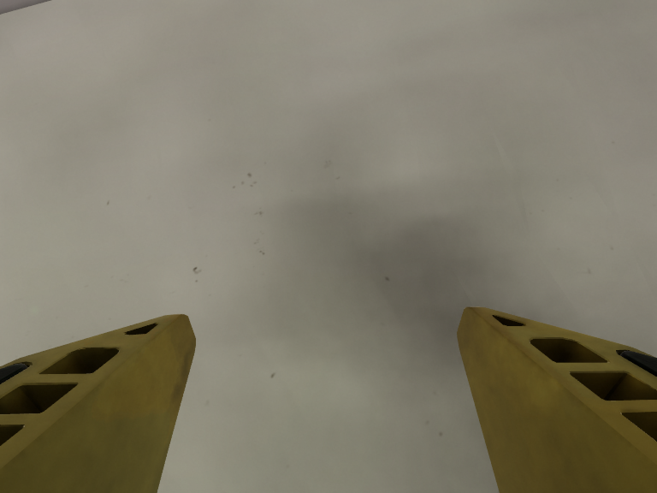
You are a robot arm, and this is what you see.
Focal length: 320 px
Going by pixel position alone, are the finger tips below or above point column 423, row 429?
Above
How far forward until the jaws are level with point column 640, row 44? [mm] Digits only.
176
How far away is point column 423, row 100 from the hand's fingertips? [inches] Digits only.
7.4
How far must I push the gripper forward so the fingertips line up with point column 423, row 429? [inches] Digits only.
0.5
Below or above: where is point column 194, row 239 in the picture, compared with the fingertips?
Above
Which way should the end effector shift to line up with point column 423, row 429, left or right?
right
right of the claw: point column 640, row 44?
Yes
